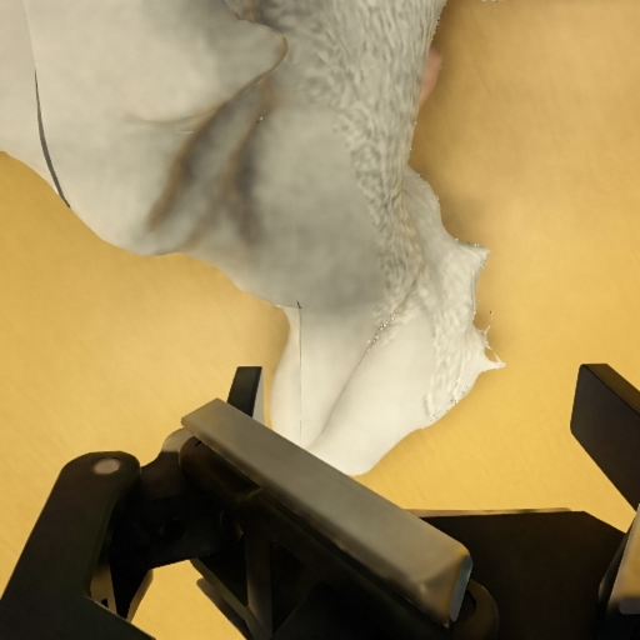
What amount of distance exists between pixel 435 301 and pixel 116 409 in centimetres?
15.0

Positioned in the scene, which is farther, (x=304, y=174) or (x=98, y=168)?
(x=304, y=174)

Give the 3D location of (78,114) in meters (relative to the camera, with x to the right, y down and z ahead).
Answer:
(-0.047, -0.040, 0.116)

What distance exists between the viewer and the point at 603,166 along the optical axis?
0.230 m

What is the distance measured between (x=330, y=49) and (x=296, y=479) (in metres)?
0.097

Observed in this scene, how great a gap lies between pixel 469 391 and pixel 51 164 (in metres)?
0.196

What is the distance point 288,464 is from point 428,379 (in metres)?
0.142

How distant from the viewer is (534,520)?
0.098 m

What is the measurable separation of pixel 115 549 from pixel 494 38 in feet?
0.668

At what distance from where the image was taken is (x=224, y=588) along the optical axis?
11.1 cm

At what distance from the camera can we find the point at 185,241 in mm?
143

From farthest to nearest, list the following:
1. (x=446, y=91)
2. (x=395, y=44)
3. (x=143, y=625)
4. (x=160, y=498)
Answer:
(x=143, y=625) → (x=446, y=91) → (x=395, y=44) → (x=160, y=498)

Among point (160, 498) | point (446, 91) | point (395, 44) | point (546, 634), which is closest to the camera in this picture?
point (546, 634)

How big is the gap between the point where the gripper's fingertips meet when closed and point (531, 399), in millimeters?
113

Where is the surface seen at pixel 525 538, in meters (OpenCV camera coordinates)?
(0.033, 0.035, 0.094)

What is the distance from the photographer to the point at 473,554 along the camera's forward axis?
0.298 feet

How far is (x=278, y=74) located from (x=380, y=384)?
12.8 centimetres

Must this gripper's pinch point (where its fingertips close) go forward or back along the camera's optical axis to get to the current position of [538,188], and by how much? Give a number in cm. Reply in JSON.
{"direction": "forward", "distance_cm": 5.7}

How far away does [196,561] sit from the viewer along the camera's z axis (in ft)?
0.389

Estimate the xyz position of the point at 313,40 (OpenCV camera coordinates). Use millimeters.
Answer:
(-2, -63, 133)

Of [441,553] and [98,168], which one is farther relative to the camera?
[98,168]

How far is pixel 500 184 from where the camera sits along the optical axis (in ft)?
0.759

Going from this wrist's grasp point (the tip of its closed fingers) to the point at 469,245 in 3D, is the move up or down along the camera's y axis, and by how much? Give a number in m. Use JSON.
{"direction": "up", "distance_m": 0.043}

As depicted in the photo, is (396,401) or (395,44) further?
(396,401)

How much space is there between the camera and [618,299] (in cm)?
24.9

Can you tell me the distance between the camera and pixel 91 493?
102 mm

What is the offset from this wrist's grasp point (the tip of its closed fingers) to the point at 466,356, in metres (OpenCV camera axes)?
(0.030, -0.002, 0.056)
